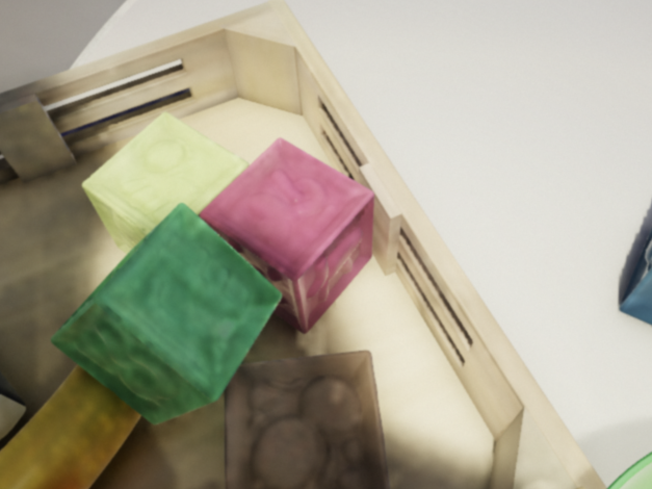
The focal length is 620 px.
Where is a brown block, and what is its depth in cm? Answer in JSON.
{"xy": [318, 478], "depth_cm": 20.7}
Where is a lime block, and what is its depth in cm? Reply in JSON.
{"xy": [176, 168], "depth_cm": 27.6}
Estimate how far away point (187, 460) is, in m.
0.263
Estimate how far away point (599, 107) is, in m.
0.345
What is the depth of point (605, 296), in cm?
28.9
